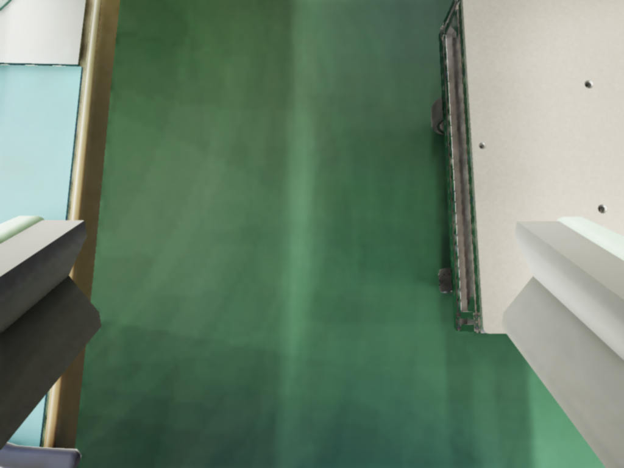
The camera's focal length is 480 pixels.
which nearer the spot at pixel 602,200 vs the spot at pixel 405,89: spot at pixel 602,200
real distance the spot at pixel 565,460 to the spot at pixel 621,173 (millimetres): 605
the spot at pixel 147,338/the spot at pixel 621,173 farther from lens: spot at pixel 147,338
